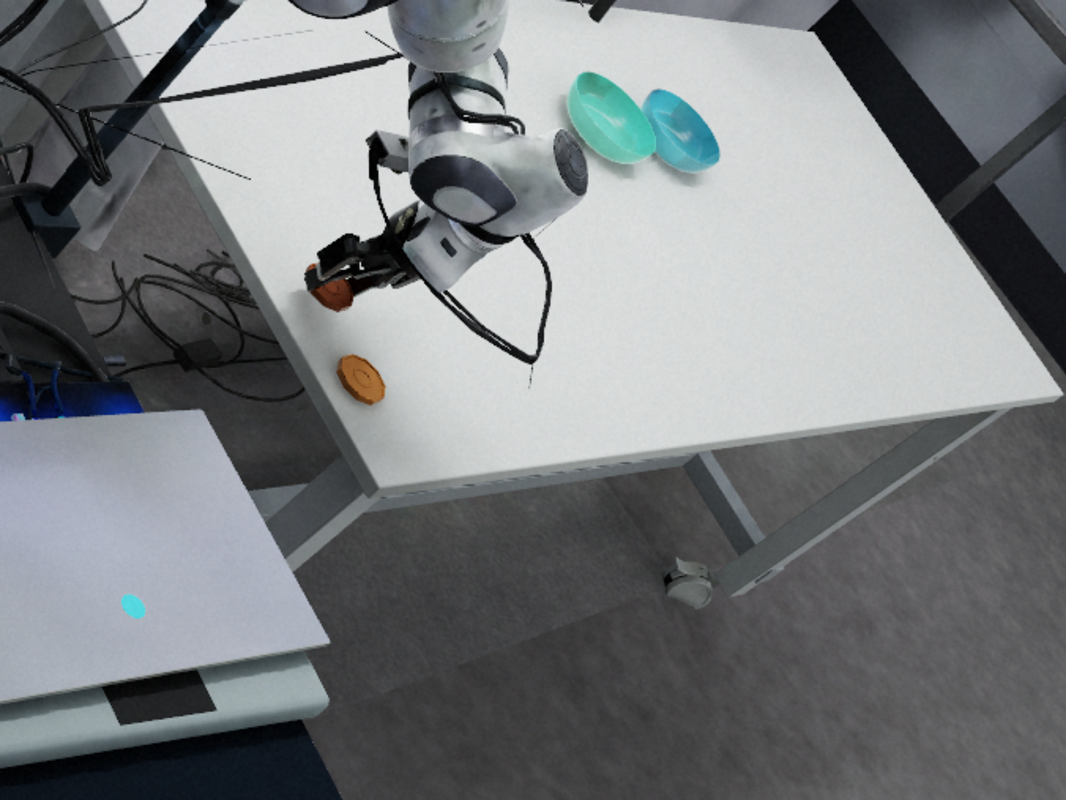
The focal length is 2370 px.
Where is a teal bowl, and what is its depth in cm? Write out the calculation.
Location: (678, 119)
Endpoints: (646, 97), (708, 169)
Size in pixels = √((708 − 646)² + (169 − 97)²) = 95 px
Real size ≈ 13.4 cm
Depth = focal length × real size ÷ size in pixels = 2370 × 13.4 ÷ 95 = 334.3 cm
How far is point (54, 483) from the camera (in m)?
1.980
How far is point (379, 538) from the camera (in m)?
3.773
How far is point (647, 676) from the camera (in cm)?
400.7
